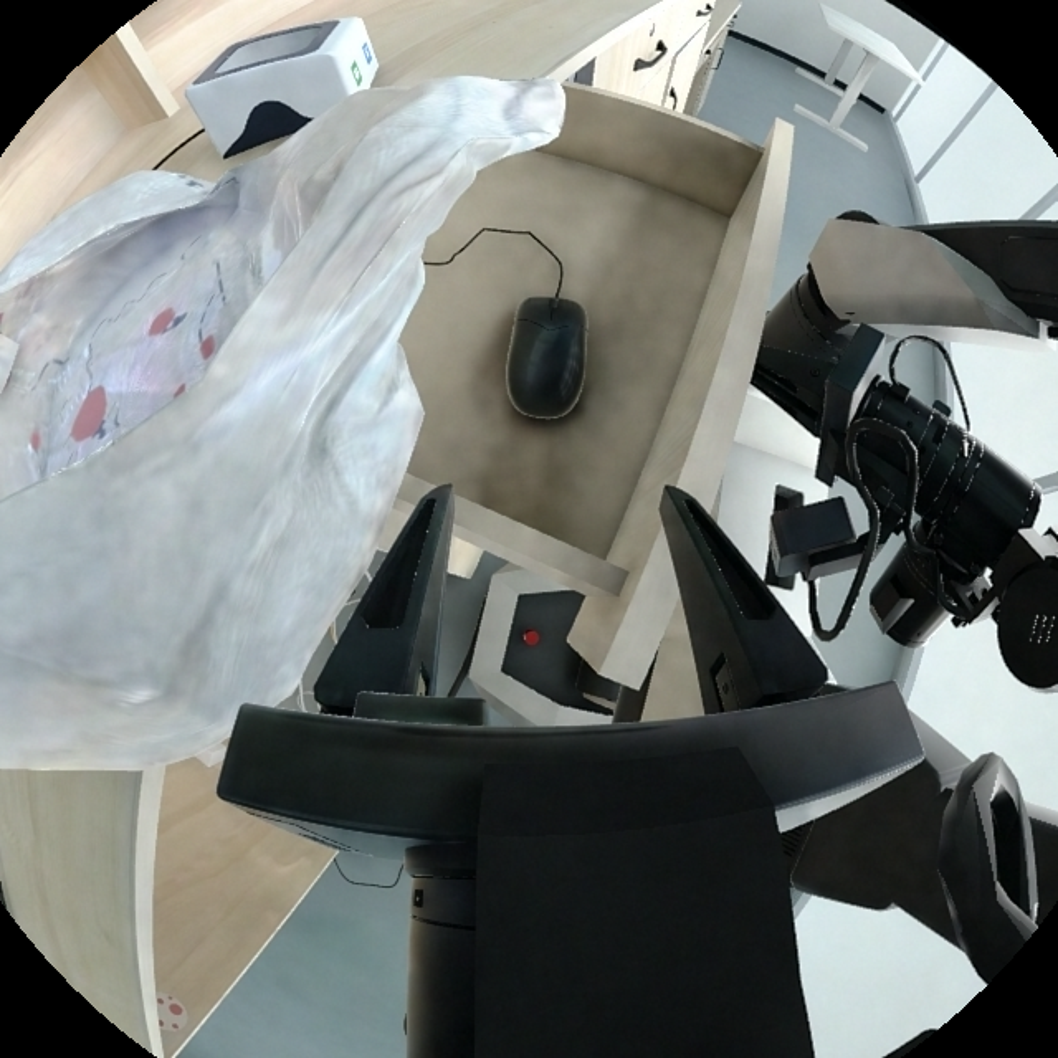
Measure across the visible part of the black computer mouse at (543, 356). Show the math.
True span ≈ 5.1 cm
Opposite edges: (507, 354), (585, 360)
Span in the image = √((585 - 507)² + (360 - 354)²) = 78 px
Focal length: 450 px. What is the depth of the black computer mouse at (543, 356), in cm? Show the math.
Depth = focal length · true span / span in the image = 450 · 5.1 / 78 = 29.4 cm
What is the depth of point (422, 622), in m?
0.085
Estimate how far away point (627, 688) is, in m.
0.407
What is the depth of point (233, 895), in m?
0.519
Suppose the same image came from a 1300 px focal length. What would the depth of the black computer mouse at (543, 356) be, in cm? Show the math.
Depth = focal length · true span / span in the image = 1300 · 5.1 / 78 = 85.0 cm
